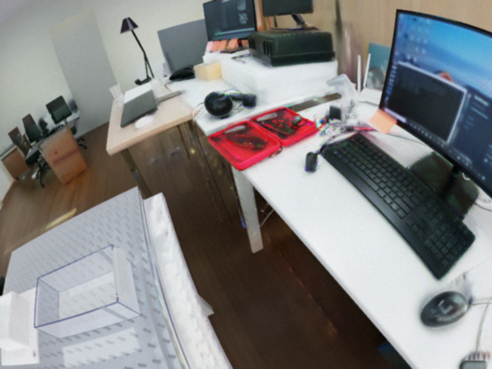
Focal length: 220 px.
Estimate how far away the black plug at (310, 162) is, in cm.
51.7
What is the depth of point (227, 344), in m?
0.811
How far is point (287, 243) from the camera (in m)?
1.171
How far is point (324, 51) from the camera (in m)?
0.767
